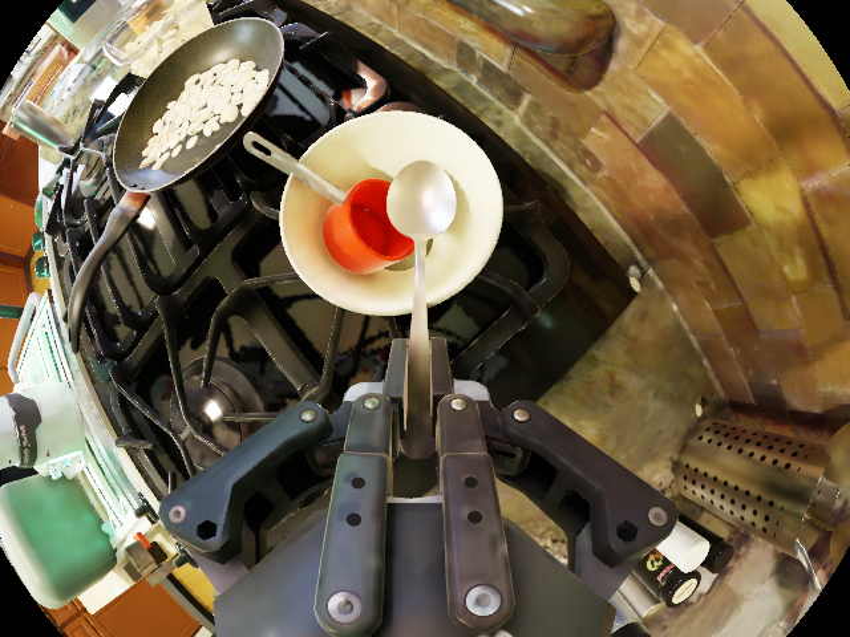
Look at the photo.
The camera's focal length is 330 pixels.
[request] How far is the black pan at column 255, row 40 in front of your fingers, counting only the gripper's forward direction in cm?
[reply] Roughly 20.6 centimeters.
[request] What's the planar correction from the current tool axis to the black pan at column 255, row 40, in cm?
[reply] 16.5 centimeters to the left, 22.1 centimeters up.
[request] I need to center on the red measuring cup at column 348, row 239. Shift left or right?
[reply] Left.
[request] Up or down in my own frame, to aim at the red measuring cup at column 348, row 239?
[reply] Up.
